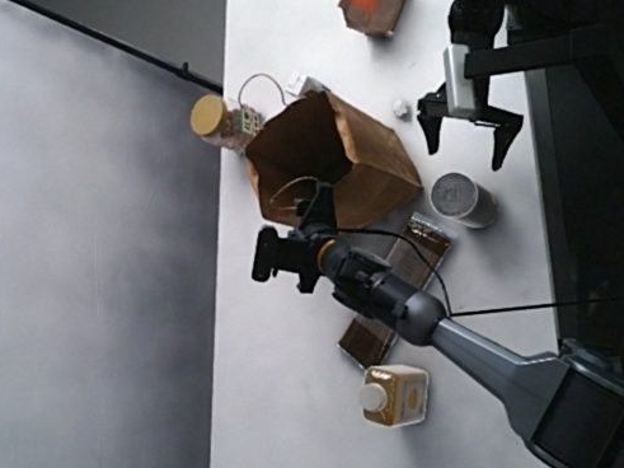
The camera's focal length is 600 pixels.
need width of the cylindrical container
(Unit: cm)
6.8 cm
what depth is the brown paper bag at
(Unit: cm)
123.4 cm
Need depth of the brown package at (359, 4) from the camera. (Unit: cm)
118.3 cm
